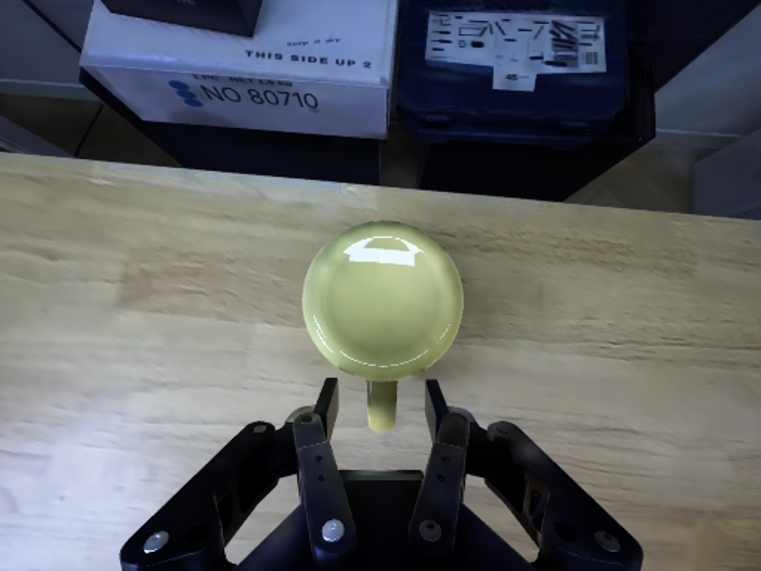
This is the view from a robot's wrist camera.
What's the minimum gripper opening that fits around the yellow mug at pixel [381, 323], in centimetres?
Close to 8.0 centimetres.
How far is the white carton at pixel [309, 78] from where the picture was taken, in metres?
I'd estimate 0.418 metres.
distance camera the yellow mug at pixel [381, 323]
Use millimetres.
Close to 156 millimetres.
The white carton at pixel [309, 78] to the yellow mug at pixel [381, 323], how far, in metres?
About 0.409 metres.
